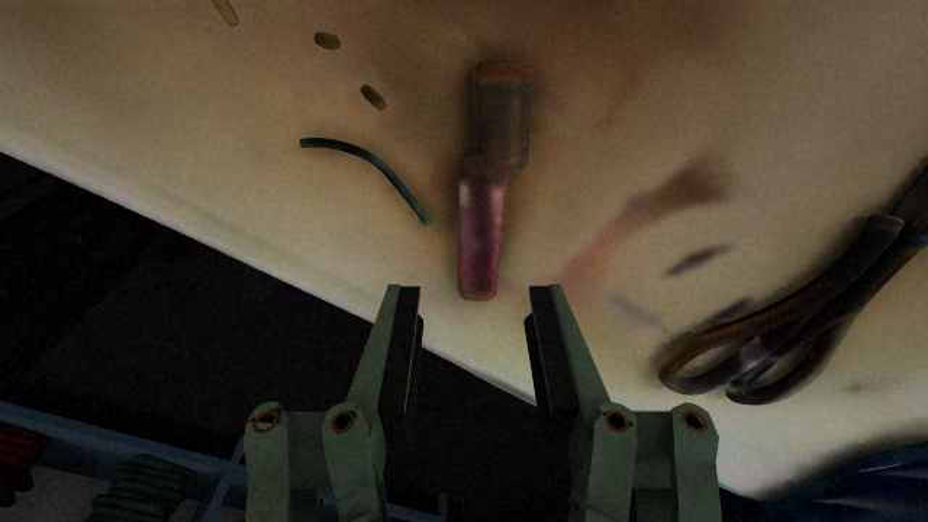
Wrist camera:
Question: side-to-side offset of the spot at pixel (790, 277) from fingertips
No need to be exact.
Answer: 15 cm to the right

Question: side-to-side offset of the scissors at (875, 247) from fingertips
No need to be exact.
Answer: 16 cm to the right

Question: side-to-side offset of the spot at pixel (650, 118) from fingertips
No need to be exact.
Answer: 6 cm to the right

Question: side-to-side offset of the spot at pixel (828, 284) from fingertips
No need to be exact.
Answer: 16 cm to the right

